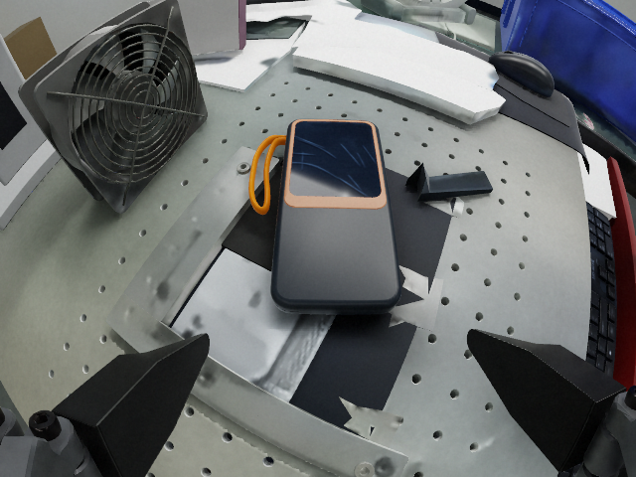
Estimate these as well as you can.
Q1. How far is the spot at pixel (231,271) from me, looking through this camera? Give it in mm.
A1. 174

Q2. How much farther off is the black mouse at pixel (531,79) than the fan at pixel (100,80)? Give it in mm.
A2. 135

Q3. Tell me if the spot at pixel (343,464) is nearer to the camera than 70mm. Yes or no?
A3. no

Q4. Camera-to-black clip at pixel (428,183) range? Give it in mm.
A4. 201

